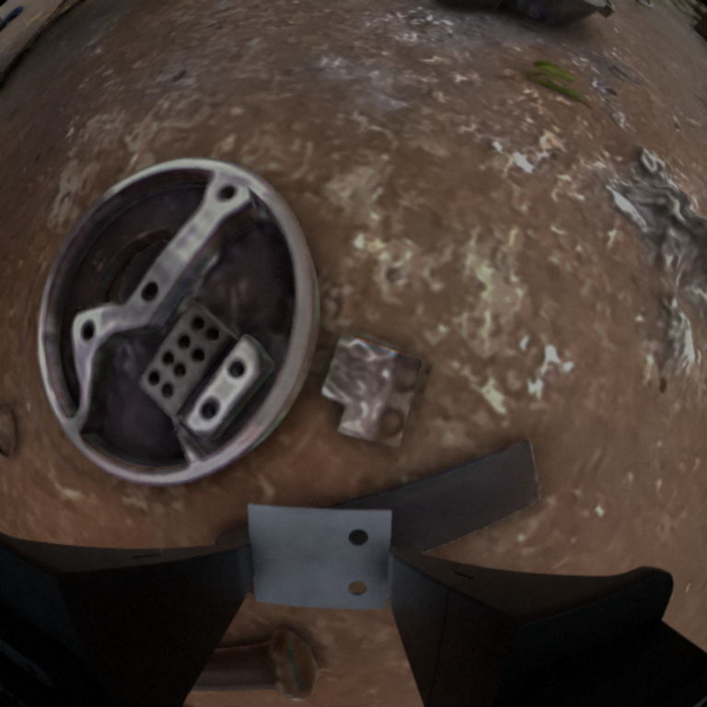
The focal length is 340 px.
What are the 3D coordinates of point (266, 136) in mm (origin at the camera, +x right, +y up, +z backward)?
(-47, 116, -153)

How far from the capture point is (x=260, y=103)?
0.510ft

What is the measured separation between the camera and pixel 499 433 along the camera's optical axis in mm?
140

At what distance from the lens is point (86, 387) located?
4.69 inches

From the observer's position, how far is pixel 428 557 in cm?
7.1

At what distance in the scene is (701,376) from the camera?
14.2cm

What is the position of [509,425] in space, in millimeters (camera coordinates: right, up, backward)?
(70, -32, -140)

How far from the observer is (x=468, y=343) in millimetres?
143

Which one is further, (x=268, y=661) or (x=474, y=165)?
(x=474, y=165)

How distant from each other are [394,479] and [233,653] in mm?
128

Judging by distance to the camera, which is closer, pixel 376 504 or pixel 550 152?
pixel 376 504

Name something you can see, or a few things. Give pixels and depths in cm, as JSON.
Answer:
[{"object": "metal rod", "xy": [282, 660], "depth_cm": 10.5}, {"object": "small square plate", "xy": [283, 559], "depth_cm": 8.9}, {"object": "round metal cover", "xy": [172, 398], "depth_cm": 12.0}]

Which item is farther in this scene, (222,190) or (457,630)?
(222,190)

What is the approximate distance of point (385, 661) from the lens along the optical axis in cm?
12.9

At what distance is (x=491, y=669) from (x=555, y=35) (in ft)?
1.254

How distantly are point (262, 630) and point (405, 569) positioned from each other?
0.127 metres

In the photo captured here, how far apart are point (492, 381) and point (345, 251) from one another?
0.087 m

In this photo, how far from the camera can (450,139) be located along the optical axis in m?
0.153
